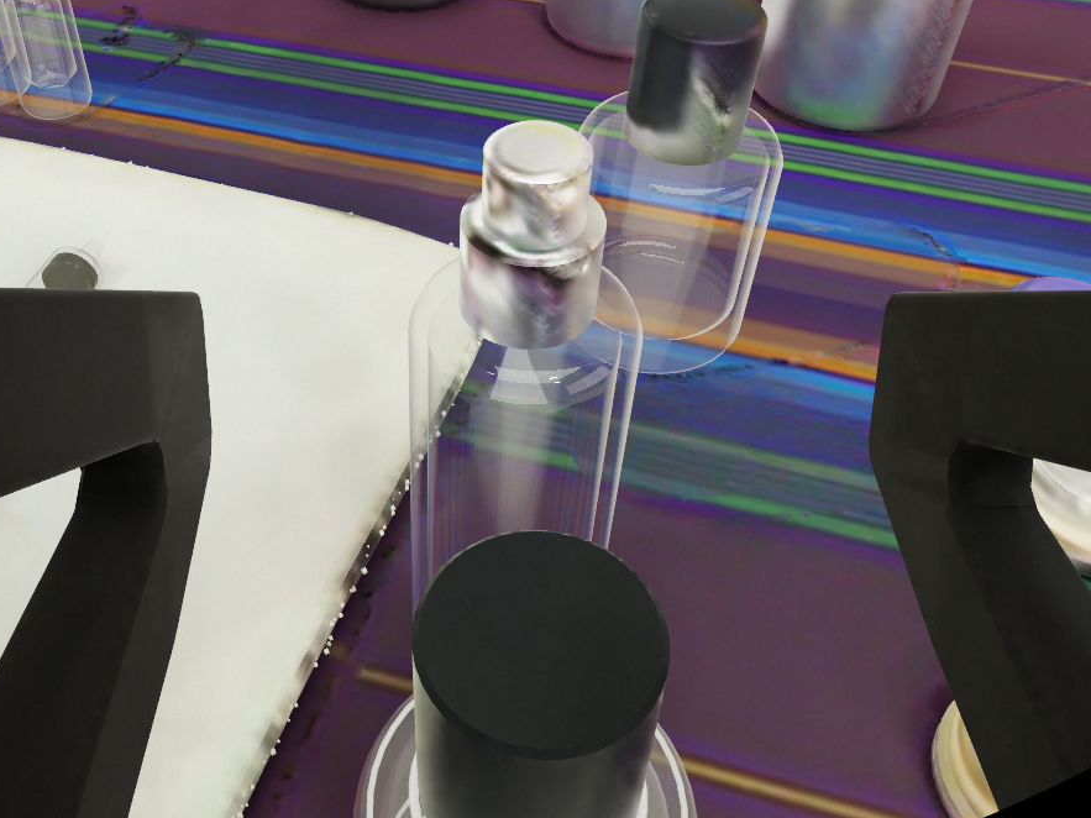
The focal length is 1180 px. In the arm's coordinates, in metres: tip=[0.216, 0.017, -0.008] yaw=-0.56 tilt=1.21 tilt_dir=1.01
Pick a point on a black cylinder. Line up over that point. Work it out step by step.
Black cylinder: at (533, 806)
Going straight down, the gripper lands at: (521, 672)
Error right in the image ≈ 0.002 m
Error up in the image ≈ -0.008 m
Image right, in the arm's axes = (cos(yaw), sin(yaw)) = (cos(-0.56), sin(-0.56)) = (0.847, -0.531)
Image up, in the arm's axes = (-sin(yaw), cos(yaw)) = (0.531, 0.847)
Move = error right × image right + error up × image up = 0.002 × (0.847, -0.531) + (-0.008) × (0.531, 0.847) = (-0.003, -0.008) m
Goal = tip + move = (0.216, 0.017) + (-0.003, -0.008) = (0.213, 0.009) m
Distance to move = √((-0.003)² + (-0.008)²) = 0.009 m
Already lined up (within 0.02 m)? 0.009 < 0.02, so yes
